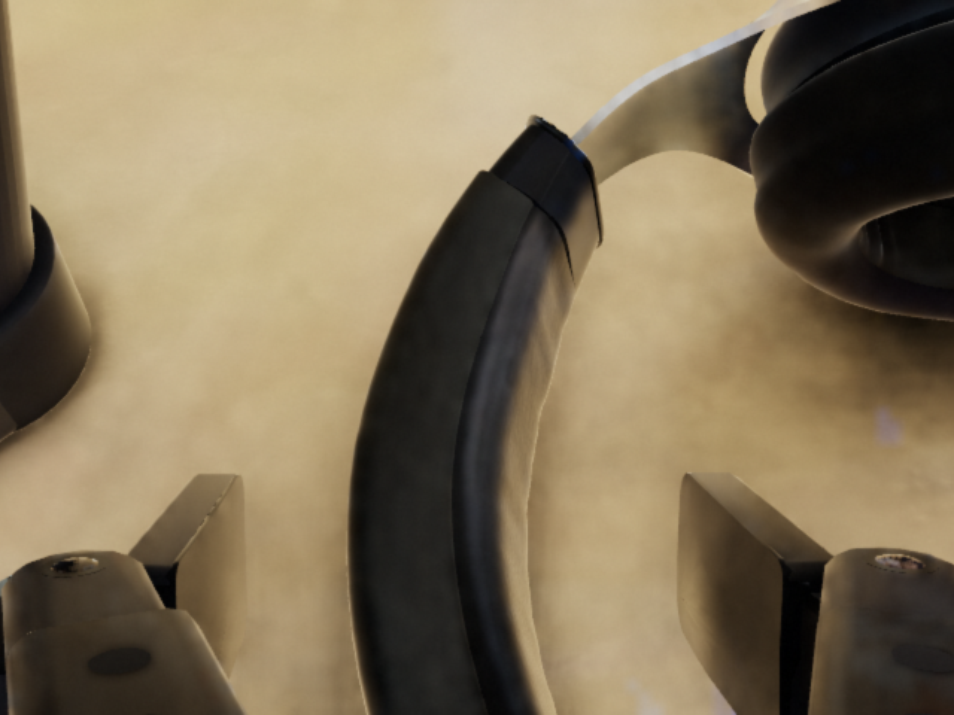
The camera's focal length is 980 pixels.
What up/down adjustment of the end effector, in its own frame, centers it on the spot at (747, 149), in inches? up by 2.3 in
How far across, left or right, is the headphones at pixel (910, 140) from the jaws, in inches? right by 2.6 in
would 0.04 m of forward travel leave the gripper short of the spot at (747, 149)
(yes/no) yes
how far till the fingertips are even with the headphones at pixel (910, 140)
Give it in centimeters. 1.7 cm
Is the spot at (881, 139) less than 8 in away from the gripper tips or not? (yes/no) yes
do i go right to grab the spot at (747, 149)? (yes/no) yes
